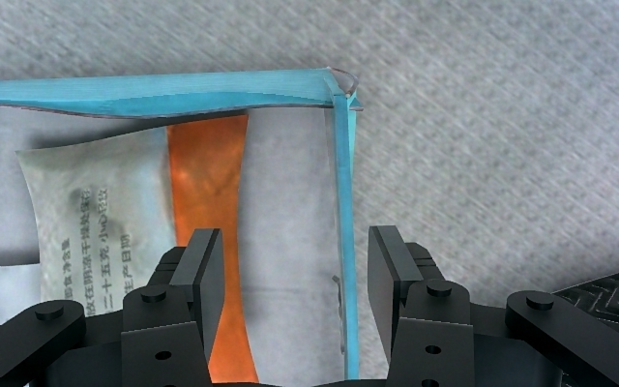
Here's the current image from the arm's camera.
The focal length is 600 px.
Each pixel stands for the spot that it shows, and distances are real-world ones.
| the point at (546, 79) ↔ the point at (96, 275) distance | 213 mm |
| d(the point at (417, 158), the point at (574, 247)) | 93 mm |
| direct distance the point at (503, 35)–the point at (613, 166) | 85 mm |
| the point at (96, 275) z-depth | 239 mm |
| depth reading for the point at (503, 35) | 267 mm |
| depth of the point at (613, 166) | 286 mm |
